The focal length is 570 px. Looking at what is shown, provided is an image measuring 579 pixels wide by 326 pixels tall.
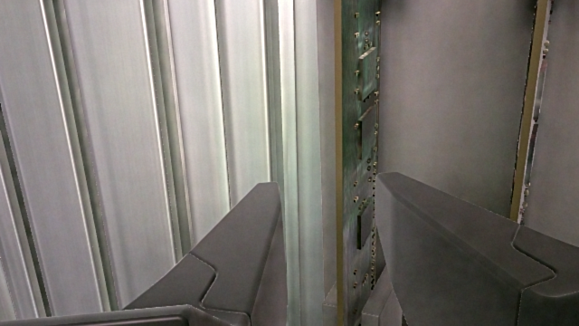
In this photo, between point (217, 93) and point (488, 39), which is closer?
point (488, 39)

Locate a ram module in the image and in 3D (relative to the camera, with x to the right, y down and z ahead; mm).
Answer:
(520, 186), at (43, 4, 107)

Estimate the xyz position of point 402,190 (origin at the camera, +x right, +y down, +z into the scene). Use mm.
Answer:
(19, 5, 95)

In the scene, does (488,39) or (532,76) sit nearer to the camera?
(532,76)

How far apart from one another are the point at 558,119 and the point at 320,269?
8.5 centimetres

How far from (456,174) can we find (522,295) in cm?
8.6

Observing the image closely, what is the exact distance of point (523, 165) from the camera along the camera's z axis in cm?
10.5

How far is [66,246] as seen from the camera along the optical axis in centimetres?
23.0

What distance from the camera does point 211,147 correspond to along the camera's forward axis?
18.0cm

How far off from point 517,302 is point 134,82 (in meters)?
0.148

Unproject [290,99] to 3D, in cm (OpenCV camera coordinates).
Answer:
(0.0, -2.0, 17.6)

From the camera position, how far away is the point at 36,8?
18.8 cm

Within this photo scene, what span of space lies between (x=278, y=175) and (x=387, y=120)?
0.053 m

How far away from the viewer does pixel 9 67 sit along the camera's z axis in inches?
8.01

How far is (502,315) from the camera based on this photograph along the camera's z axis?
64mm

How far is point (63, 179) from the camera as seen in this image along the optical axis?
0.704 ft

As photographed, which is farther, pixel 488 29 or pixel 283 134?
pixel 283 134

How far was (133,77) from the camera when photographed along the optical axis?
0.598 ft
